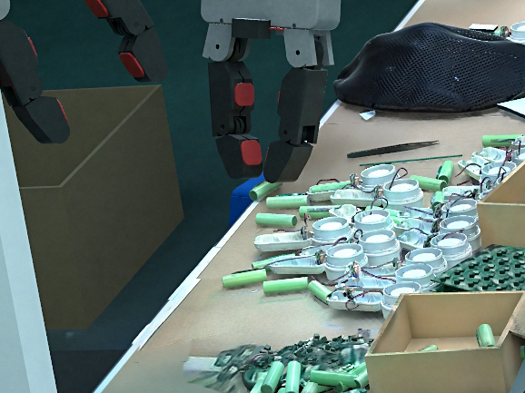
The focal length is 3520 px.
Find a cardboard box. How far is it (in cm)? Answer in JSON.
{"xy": [488, 370], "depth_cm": 348.8}
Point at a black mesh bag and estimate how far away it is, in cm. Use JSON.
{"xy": [430, 81], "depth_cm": 433.8}
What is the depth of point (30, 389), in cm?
235.0
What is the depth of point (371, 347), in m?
3.535
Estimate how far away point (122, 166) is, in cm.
595.2
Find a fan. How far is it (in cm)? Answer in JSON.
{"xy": [293, 241], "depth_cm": 395.8}
